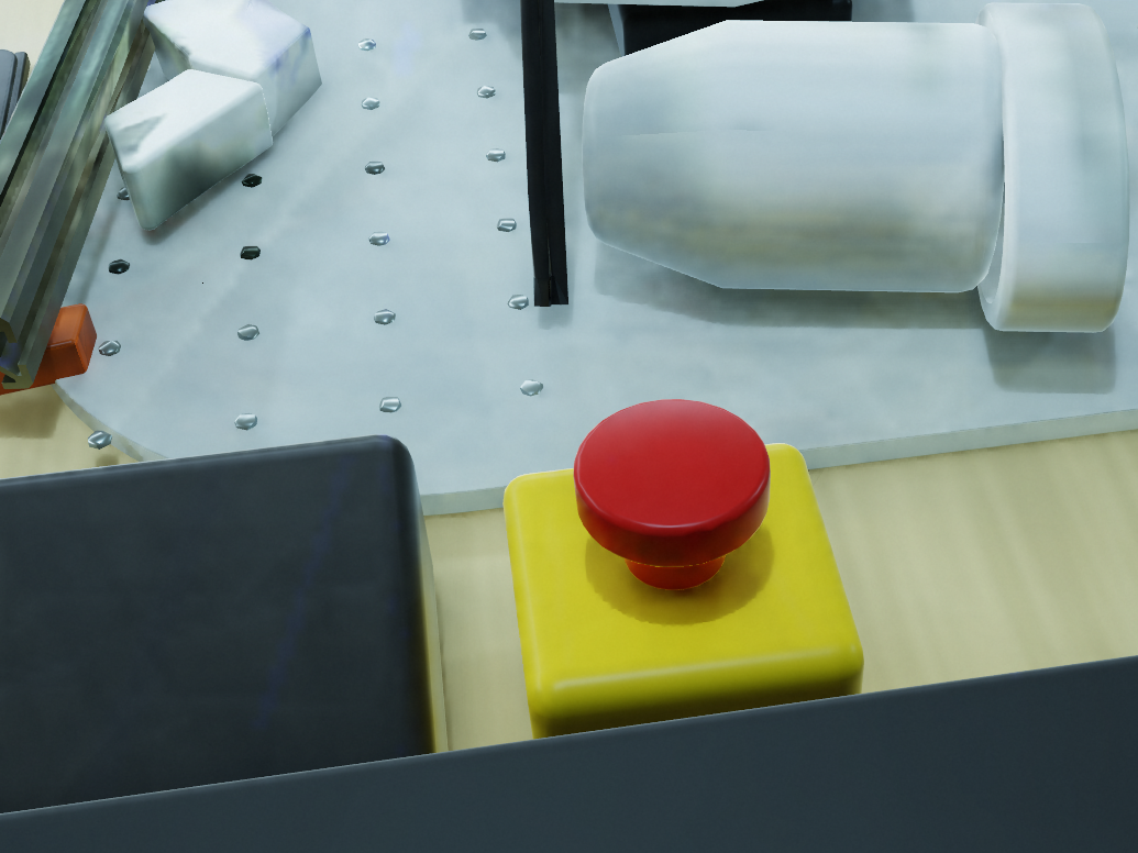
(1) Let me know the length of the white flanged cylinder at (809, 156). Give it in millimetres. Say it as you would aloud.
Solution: one hundred forty-eight millimetres
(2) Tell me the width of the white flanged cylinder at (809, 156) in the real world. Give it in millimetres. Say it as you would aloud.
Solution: seventy-four millimetres
